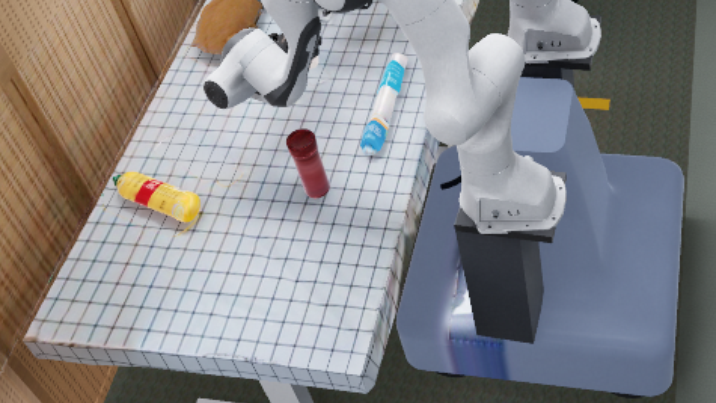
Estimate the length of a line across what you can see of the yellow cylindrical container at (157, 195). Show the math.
Real span ≈ 20.0 cm
Edges: (117, 181), (198, 211)
Apparent span = √((198 − 117)² + (211 − 181)²) = 86 px
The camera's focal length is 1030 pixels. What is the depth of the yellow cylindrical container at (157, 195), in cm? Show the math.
Depth = focal length × real span / apparent span = 1030 × 20.0 / 86 = 239.5 cm
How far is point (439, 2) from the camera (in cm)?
180.6
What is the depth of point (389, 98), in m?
2.399
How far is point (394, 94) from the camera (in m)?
2.416
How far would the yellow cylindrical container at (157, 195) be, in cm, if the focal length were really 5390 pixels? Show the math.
Depth = focal length × real span / apparent span = 5390 × 20.0 / 86 = 1253.5 cm
